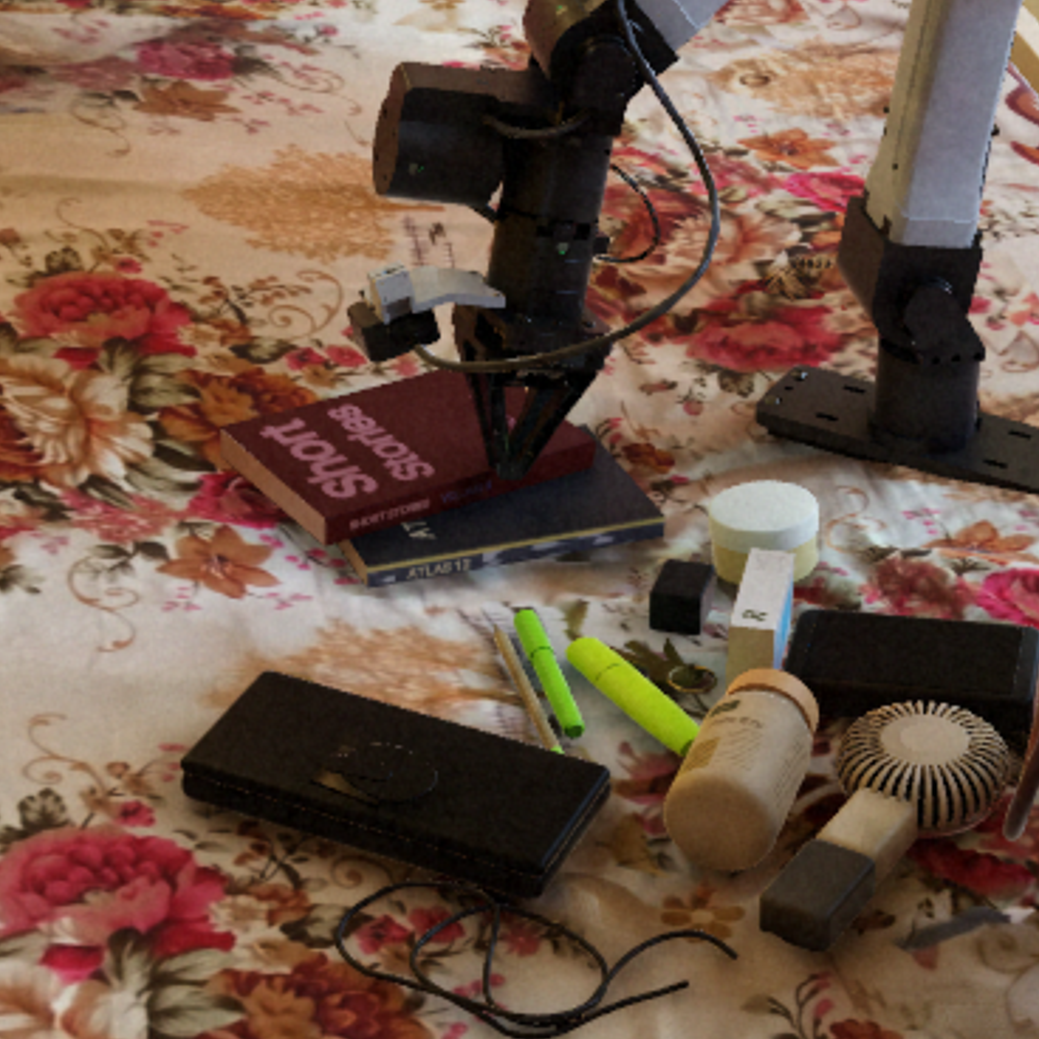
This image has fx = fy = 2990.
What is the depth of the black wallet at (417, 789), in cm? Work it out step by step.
True size ≈ 19.4 cm
Edges: (209, 730), (580, 836)
Size in the image = √((580 - 209)² + (836 - 730)²) = 386 px
Depth = focal length × true size / size in the image = 2990 × 19.4 / 386 = 150.3 cm
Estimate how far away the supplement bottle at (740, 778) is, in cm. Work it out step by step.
True size ≈ 5.5 cm
Edges: (689, 753), (791, 804)
Size in the image = √((791 - 689)² + (804 - 753)²) = 114 px
Depth = focal length × true size / size in the image = 2990 × 5.5 / 114 = 144.3 cm
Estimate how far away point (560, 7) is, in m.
1.605
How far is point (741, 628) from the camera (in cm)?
153.5
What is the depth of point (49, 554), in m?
1.646
